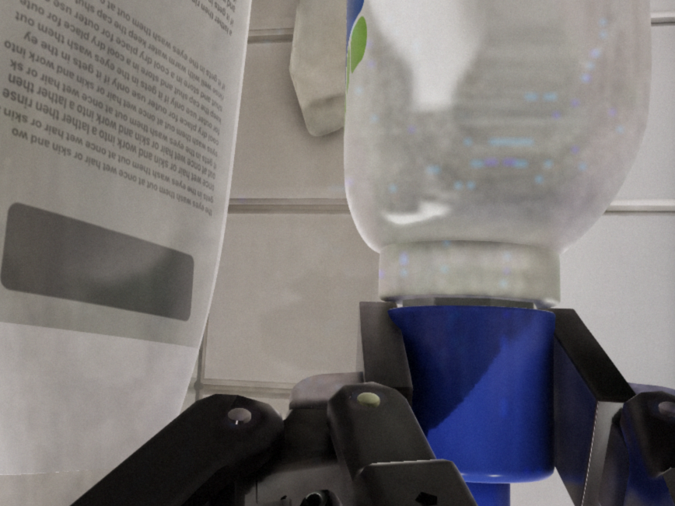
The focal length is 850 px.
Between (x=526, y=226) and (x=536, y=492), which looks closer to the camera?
(x=526, y=226)

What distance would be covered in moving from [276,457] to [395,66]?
58 mm

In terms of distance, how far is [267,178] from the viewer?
35.1 cm

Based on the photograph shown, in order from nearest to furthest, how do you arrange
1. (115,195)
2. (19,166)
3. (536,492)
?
(19,166), (115,195), (536,492)

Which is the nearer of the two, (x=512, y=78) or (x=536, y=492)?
(x=512, y=78)

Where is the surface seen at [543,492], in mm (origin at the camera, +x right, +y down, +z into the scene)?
(74, 86, 312)

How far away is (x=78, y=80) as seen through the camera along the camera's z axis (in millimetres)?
146

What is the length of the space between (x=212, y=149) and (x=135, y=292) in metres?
0.043

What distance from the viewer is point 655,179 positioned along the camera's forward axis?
1.062 feet

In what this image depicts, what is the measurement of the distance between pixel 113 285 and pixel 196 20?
6.2 cm

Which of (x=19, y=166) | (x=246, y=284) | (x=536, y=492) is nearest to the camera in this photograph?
(x=19, y=166)

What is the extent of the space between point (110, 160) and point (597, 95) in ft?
0.277

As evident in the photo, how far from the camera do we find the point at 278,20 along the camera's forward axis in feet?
1.187

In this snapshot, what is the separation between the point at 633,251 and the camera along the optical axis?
0.321 m

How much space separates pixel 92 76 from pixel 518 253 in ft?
0.265

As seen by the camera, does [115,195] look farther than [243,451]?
Yes

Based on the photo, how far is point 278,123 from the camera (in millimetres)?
354

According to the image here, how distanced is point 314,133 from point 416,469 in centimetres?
25.4

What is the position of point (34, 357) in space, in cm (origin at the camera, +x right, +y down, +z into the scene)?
(-4.9, 1.7, 13.5)

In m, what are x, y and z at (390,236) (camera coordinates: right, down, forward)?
(0.009, -0.003, 0.151)

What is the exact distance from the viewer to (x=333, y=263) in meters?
0.340

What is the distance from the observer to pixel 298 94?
0.332m

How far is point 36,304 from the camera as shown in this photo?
136 mm
